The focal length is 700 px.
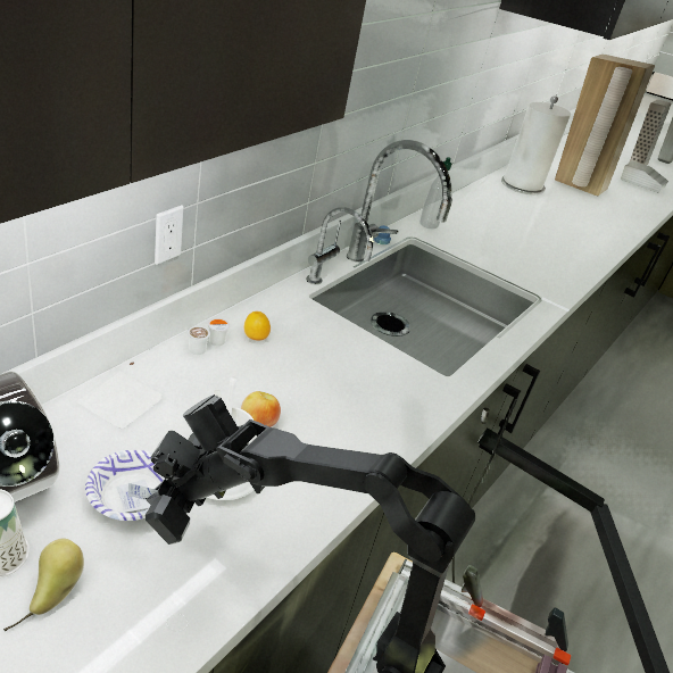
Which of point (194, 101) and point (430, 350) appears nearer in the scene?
point (194, 101)

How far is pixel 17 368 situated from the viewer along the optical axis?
122.7 cm

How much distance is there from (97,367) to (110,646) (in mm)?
588

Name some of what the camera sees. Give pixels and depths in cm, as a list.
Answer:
- white napkin (122, 396): 136.8 cm
- pear (56, 567): 98.7 cm

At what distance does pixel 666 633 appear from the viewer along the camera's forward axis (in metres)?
2.245

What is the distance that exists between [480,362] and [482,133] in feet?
3.670

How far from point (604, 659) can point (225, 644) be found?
1530 mm

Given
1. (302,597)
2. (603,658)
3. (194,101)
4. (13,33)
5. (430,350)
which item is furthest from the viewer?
(603,658)

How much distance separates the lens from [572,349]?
7.973ft

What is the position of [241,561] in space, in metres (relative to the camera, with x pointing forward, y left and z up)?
(1.123, 0.155, -0.361)

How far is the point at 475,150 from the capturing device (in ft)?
8.267

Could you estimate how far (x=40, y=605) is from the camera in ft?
3.183

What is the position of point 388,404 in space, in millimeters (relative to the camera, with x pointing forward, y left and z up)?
(1507, -105, -143)

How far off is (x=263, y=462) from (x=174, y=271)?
683 mm

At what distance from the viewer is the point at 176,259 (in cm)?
146.0

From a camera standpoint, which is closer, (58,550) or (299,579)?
(58,550)

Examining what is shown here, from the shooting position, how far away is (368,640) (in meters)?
1.119

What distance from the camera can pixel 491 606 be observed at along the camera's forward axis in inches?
48.14
